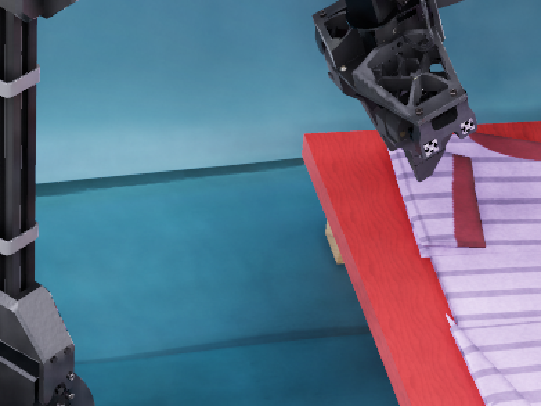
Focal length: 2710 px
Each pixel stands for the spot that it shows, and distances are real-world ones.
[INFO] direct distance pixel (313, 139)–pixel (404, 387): 0.3 meters
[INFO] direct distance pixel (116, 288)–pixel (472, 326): 0.3 meters
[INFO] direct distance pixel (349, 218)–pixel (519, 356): 0.2 meters
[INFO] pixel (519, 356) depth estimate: 1.9 meters
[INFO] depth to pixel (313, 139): 2.1 meters
